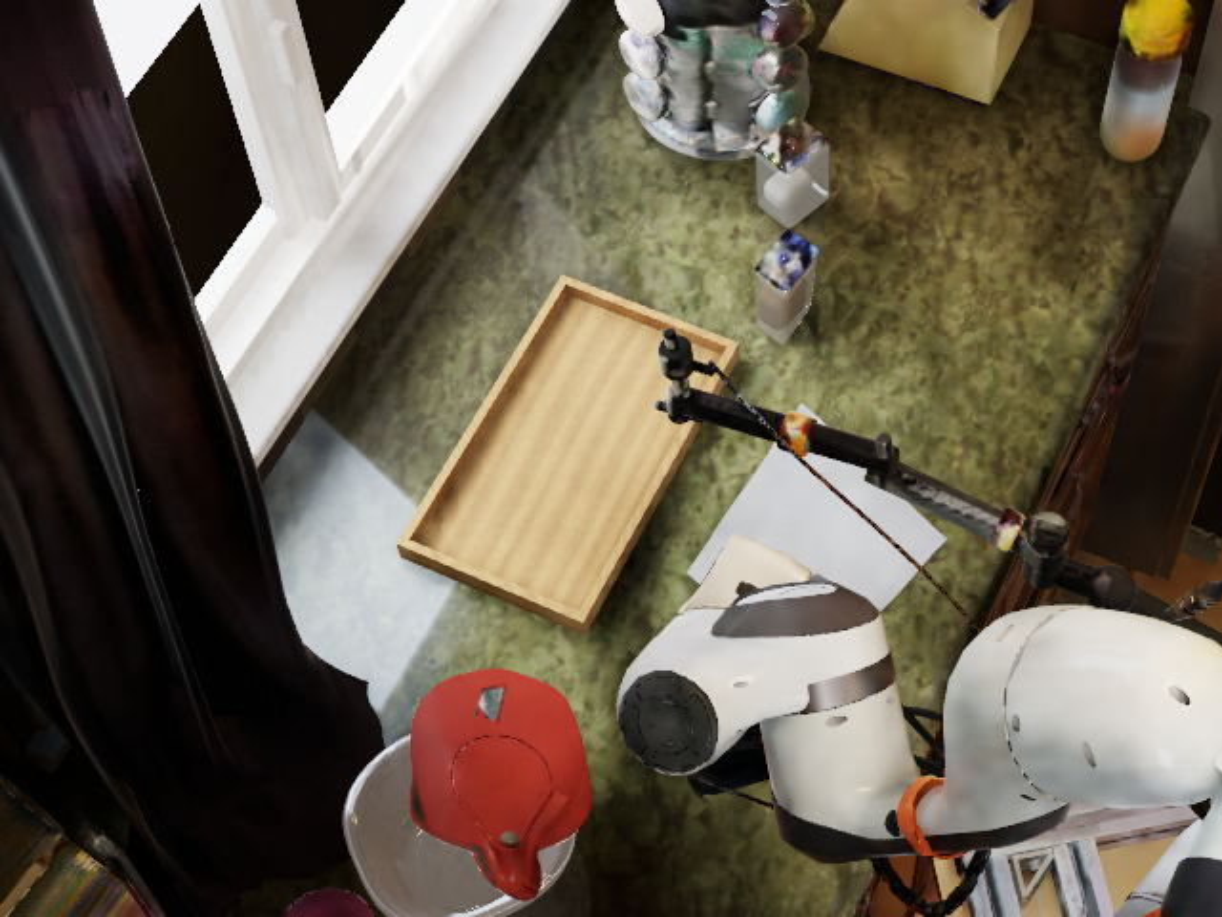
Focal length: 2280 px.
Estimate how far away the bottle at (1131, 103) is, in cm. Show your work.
Real size ≈ 6.0 cm
Edges: (1105, 98), (1168, 111)
Size in pixels = √((1168 − 1105)² + (111 − 98)²) = 64 px
Depth = focal length × real size ÷ size in pixels = 2280 × 6.0 ÷ 64 = 213.8 cm
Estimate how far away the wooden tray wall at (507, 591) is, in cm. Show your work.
Real size ≈ 16.4 cm
Edges: (405, 548), (574, 620)
Size in pixels = √((574 − 405)² + (620 − 548)²) = 184 px
Depth = focal length × real size ÷ size in pixels = 2280 × 16.4 ÷ 184 = 203.2 cm
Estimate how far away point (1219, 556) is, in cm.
296.8
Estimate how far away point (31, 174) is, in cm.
141.9
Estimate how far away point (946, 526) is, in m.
1.987
